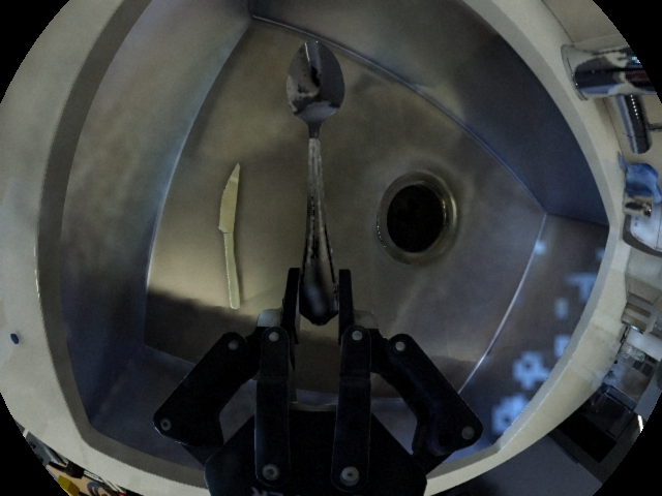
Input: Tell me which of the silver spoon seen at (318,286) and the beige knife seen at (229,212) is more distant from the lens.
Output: the beige knife
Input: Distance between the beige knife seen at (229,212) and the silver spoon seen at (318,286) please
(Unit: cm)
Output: roughly 14.1 cm
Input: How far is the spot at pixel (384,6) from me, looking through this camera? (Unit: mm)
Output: roughly 126 mm
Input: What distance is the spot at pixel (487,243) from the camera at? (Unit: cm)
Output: roughly 31.9 cm
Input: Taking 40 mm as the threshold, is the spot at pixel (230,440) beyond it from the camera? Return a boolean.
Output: true
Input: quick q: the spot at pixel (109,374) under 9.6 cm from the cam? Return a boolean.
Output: false
